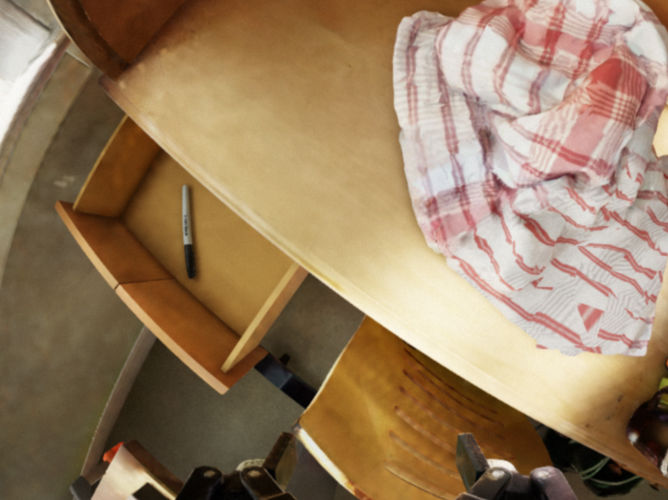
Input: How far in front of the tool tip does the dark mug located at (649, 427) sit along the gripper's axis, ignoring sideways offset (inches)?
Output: Close to 3.1 inches.
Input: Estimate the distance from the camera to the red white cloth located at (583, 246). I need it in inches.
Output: 10.6 inches.
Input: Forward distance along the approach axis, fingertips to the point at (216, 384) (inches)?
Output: 5.7 inches in the pointing direction.
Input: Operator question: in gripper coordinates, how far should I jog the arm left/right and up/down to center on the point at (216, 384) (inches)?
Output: To line the gripper up with the point at (216, 384) in its own frame, it should move 6.8 inches left and 1.6 inches down.
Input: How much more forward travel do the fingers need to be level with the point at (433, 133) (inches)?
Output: Approximately 3.2 inches.
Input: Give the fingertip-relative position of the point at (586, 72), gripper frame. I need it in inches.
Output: That's 6.0 inches right, 9.1 inches up and 0.7 inches forward.
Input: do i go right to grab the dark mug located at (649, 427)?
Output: Yes.
